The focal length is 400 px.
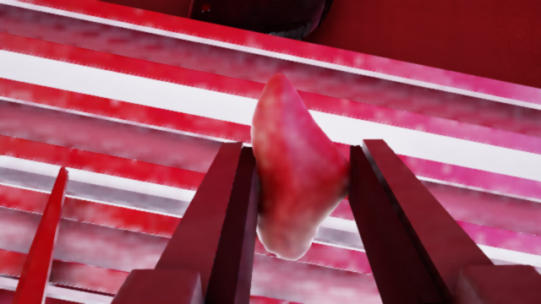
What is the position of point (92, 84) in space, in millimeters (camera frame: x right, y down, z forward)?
(-65, -25, 145)

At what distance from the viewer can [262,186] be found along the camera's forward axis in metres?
0.075

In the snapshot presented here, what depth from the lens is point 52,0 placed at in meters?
0.136

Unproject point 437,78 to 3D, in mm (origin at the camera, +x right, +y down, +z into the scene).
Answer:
(58, -26, 139)

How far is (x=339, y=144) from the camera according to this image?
0.431ft

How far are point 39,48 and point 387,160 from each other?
0.120m

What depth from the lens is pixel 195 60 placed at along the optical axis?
0.486 feet

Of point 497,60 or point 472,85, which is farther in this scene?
point 497,60

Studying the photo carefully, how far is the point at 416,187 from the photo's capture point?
6.1 cm

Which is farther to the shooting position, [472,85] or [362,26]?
[362,26]

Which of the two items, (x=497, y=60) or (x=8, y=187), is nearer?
(x=8, y=187)

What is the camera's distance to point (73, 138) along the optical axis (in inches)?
5.46

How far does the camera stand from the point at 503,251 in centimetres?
13.2

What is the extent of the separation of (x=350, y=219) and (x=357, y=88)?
52 millimetres

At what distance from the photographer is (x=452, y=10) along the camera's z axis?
200 millimetres

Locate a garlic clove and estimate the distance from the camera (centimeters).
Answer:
(295,160), 7.1 centimeters

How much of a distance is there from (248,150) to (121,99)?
0.319ft

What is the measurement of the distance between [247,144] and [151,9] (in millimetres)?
99
